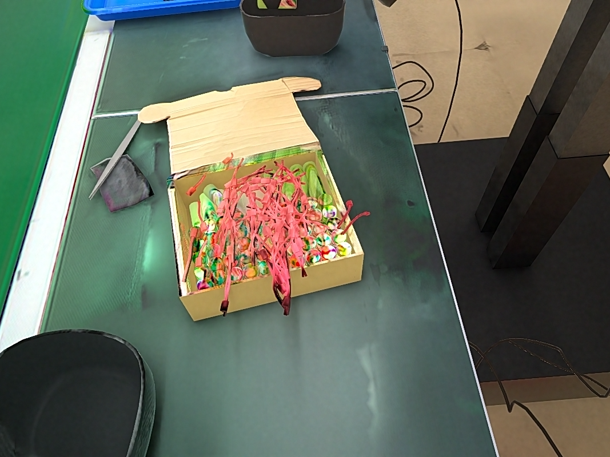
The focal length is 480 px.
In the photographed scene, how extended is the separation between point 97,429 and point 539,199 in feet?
2.417

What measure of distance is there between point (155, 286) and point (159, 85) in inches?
12.06

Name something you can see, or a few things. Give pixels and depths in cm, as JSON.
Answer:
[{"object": "dark grey cloth scrap", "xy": [134, 189], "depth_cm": 53.8}, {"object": "pink strip", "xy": [295, 242], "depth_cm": 41.3}]

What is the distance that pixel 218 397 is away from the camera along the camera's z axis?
41.4cm

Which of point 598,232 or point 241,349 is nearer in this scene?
point 241,349

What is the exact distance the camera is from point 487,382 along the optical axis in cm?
89.4

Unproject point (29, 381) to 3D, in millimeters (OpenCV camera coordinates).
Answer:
(-234, 130, 404)

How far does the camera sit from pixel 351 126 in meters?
0.586

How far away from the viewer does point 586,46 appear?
26.46 inches

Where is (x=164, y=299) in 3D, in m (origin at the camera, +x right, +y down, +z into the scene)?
(-0.138, 0.070, 0.468)

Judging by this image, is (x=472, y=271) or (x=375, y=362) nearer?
(x=375, y=362)

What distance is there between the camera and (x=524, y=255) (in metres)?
0.972

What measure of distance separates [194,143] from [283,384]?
28.0cm

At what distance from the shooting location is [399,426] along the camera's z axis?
15.53 inches

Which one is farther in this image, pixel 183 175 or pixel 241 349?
pixel 183 175

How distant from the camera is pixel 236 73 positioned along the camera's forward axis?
650mm

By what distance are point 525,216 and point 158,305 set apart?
26.30 inches

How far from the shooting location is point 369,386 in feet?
1.356
